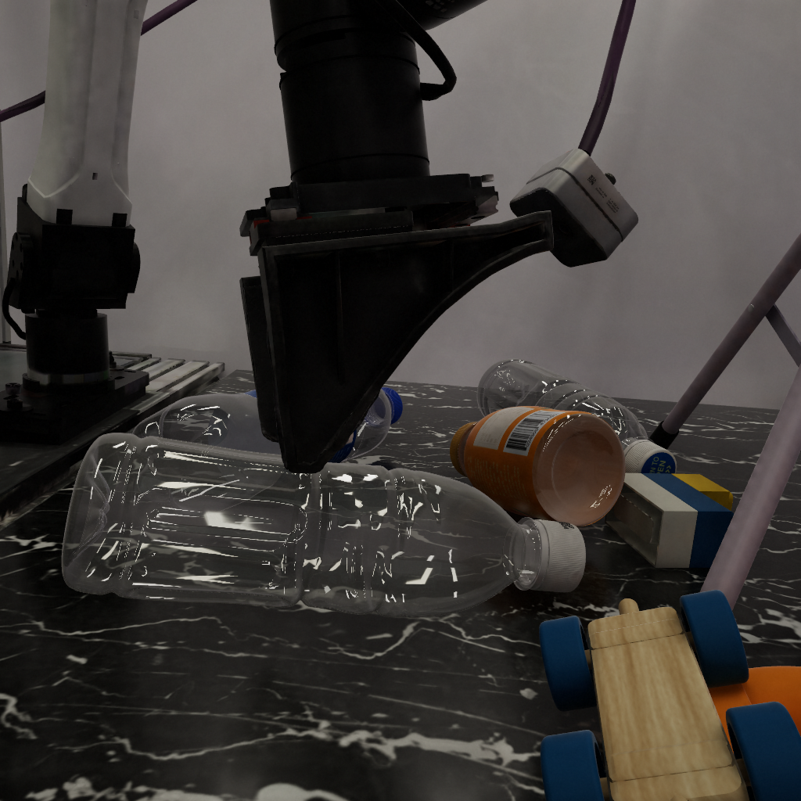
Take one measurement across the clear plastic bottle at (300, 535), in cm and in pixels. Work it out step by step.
Actual size ≈ 19.4 cm
Edge pixels: (68, 508), (547, 565)
Size in the image = √((547 − 68)² + (565 − 508)²) = 482 px
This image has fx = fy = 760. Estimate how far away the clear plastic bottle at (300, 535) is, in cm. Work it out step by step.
Depth = focal length × actual size / size in the image = 760 × 19.4 / 482 = 30.6 cm
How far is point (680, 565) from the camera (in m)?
0.398
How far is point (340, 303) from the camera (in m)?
0.251
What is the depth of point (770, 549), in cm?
43.5
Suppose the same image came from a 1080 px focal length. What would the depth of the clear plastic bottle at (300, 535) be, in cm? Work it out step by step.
Depth = focal length × actual size / size in the image = 1080 × 19.4 / 482 = 43.5 cm
